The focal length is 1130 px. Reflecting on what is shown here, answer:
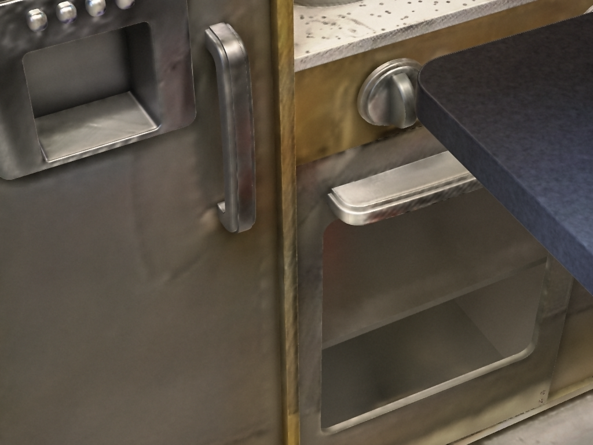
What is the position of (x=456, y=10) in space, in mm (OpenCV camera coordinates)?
(115, -153, 814)

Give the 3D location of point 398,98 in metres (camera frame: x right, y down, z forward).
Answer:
(0.073, -0.088, 0.809)

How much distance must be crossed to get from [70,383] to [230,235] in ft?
0.552

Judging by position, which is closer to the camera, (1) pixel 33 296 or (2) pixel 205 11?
(2) pixel 205 11

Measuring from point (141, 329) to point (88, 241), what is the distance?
0.356 feet

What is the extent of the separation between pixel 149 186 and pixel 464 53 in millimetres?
323

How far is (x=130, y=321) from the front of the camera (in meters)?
0.857

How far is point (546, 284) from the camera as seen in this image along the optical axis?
108.8 cm

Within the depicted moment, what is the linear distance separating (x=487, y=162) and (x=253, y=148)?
31.3 cm

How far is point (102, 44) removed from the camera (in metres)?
0.748

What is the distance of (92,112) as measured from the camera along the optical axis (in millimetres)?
764

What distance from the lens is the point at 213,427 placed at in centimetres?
98.7

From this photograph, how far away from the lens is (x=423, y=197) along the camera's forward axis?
869 millimetres

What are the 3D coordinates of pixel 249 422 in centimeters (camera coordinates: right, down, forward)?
(-4.1, 17.8, 100.8)

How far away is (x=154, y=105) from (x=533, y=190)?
0.362 metres

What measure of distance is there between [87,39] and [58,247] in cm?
14.5

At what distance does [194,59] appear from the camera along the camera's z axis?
0.738 meters

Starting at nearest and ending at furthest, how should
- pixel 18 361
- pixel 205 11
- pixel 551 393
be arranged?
pixel 205 11 < pixel 18 361 < pixel 551 393

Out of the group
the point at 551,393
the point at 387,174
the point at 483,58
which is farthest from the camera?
the point at 551,393

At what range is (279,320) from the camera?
37.06 inches

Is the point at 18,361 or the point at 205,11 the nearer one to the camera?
the point at 205,11

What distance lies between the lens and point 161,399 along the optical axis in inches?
36.65

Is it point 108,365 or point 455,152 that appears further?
point 108,365
